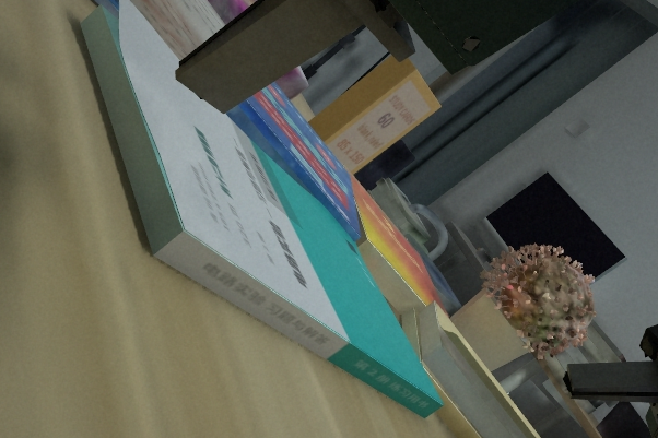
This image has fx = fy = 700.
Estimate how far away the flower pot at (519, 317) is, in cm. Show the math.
True size ≈ 11.6 cm
Edge pixels: (493, 260), (563, 351)
Size in pixels = √((563 − 493)² + (351 − 260)²) = 115 px
Depth = focal length × true size / size in pixels = 700 × 11.6 / 115 = 70.6 cm
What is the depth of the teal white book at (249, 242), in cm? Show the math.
True size ≈ 26.0 cm
Edge pixels: (98, 81), (404, 407)
Size in pixels = √((404 − 98)² + (407 − 81)²) = 447 px
Depth = focal length × true size / size in pixels = 700 × 26.0 / 447 = 40.7 cm
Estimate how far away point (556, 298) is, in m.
0.69
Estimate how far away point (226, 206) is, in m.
0.35
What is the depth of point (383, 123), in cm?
84.9
